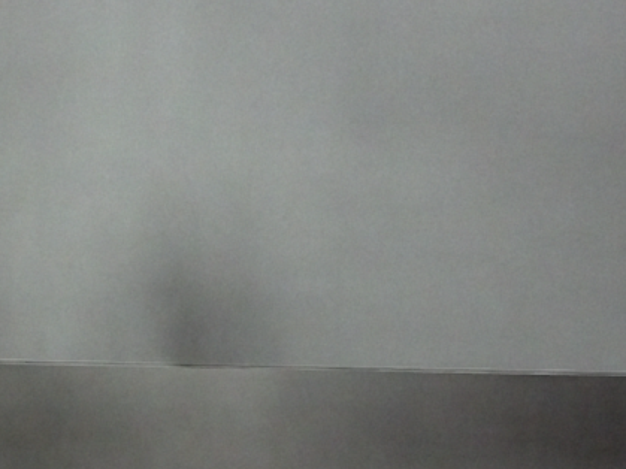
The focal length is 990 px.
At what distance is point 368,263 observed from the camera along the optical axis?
20.6cm

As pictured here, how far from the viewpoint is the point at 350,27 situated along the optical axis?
21.5 centimetres

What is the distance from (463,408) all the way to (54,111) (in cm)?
21.8

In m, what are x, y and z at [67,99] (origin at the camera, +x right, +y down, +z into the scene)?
(-0.052, -0.029, 0.208)

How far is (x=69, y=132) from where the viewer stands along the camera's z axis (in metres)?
0.207

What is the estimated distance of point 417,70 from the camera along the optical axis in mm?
214

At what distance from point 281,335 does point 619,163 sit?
8.1 cm

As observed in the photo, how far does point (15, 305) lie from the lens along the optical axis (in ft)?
0.656

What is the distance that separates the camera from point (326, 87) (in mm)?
212

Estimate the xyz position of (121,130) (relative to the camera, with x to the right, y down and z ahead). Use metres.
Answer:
(-0.041, -0.022, 0.208)

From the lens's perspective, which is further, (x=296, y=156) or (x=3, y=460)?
(x=3, y=460)

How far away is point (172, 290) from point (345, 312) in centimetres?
3.6

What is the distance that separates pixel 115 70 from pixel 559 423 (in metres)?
0.236

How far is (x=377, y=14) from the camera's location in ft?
0.708

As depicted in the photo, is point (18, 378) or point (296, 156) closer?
point (296, 156)

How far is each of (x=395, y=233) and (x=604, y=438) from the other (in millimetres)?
204

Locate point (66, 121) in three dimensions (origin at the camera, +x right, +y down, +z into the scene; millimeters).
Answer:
(-52, -24, 207)

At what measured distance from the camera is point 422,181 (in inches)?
8.27

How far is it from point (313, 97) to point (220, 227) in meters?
0.034

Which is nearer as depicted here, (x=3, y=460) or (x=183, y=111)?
(x=183, y=111)

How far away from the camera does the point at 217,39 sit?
0.213m
